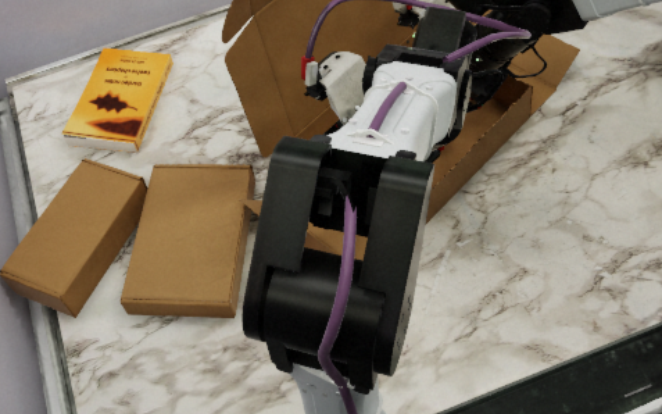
The scene depth at the orange book at pixel (x=108, y=114) is 1.050 m.
From where the picture was taken, the spot at (x=572, y=324) is about 0.845 m away.
The camera sees the brown cardboard box at pixel (x=183, y=245) at a depth of 0.901 m.
Looking through the camera, the spot at (x=554, y=145) is about 0.989 m away.
Measured from the camera, the farther of the spot at (x=272, y=121) and the spot at (x=104, y=54) is the spot at (x=104, y=54).
